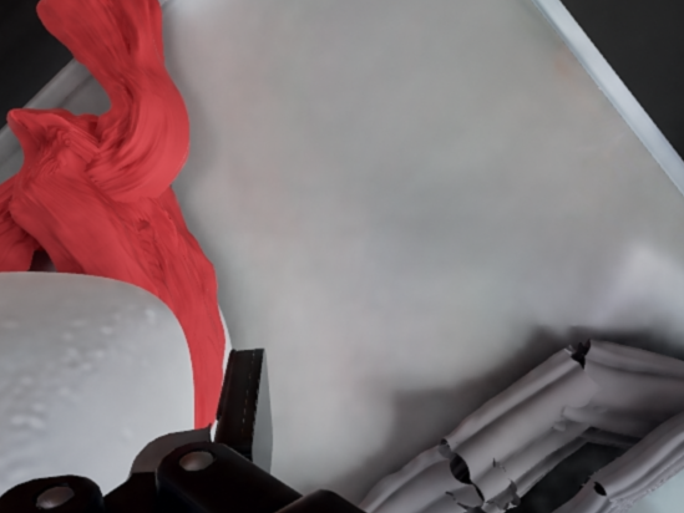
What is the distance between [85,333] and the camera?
0.216 meters

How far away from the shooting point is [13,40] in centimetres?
101.0

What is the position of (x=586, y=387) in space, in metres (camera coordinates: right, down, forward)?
(0.116, 0.063, 0.369)

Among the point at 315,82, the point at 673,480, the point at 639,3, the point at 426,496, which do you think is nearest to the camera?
the point at 315,82

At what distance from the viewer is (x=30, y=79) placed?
40.23 inches

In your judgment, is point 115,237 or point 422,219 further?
point 422,219

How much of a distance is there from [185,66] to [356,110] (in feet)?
0.259

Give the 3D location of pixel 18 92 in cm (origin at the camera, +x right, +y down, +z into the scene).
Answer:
(-42.2, -21.3, 102.5)

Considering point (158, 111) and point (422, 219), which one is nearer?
point (158, 111)

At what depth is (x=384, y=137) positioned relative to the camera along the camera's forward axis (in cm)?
35.8

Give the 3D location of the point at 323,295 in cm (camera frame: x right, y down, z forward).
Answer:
(-0.9, 1.9, 37.6)

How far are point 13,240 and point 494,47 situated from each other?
22.0cm

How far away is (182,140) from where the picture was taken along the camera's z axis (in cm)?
31.6

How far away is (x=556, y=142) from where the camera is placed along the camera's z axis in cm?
36.1

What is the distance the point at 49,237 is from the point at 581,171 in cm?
23.5

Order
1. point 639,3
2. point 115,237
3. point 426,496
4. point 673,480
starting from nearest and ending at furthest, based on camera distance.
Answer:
1. point 115,237
2. point 426,496
3. point 673,480
4. point 639,3

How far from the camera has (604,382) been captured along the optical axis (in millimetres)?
371

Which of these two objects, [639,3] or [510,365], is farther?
[639,3]

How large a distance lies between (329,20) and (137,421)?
20.7cm

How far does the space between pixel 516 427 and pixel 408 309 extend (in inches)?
3.01

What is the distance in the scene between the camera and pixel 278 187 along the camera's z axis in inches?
14.27

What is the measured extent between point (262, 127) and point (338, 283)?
8.2 cm

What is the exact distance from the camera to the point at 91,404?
0.199 meters
